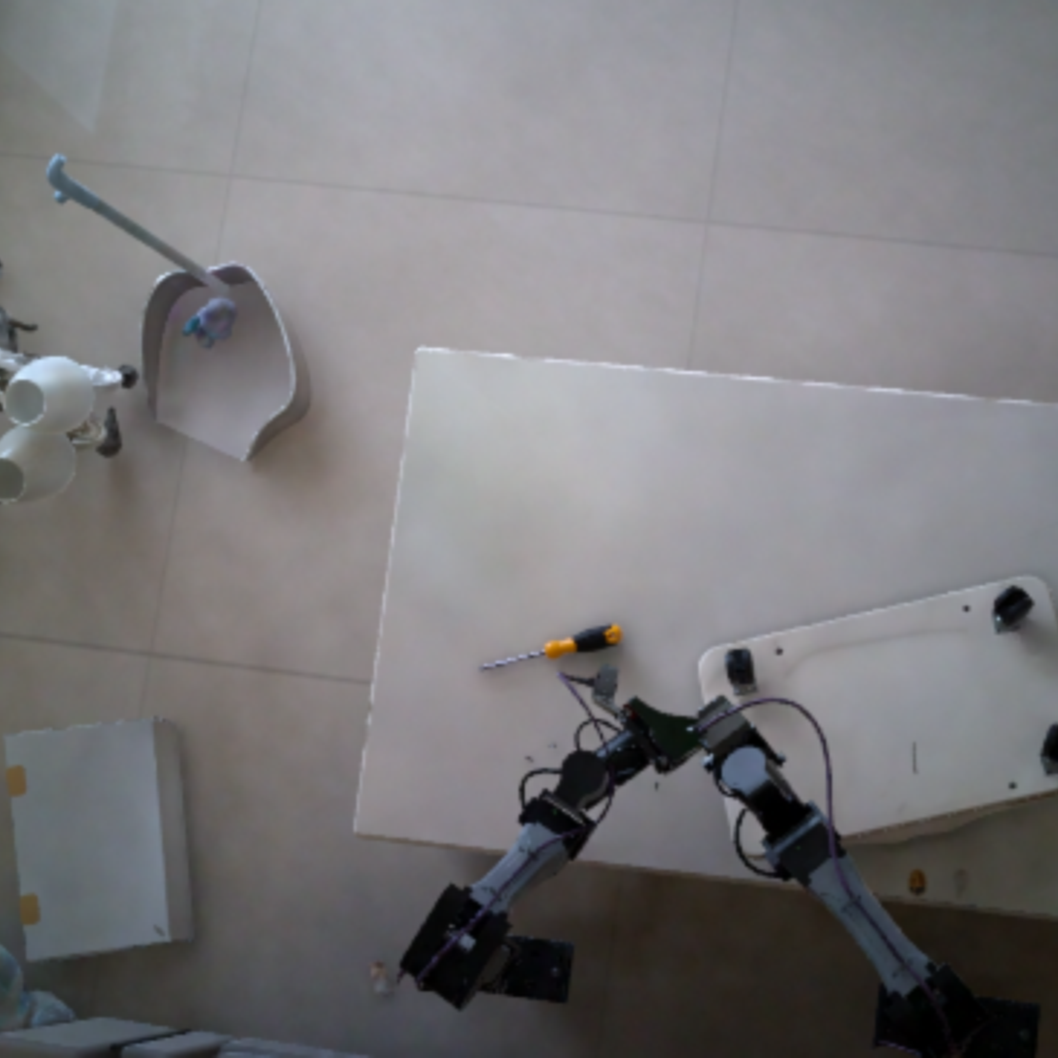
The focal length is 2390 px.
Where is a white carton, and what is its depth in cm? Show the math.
Position in the image: (91, 827)
Edges: (88, 725), (112, 953)
Size in pixels = √((112 - 88)² + (953 - 725)²) = 229 px
Actual size ≈ 34.9 cm
Depth = focal length · actual size / size in pixels = 2390 · 34.9 / 229 = 364.2 cm
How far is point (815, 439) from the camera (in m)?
3.31
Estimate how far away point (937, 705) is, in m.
3.16
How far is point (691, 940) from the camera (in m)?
3.63
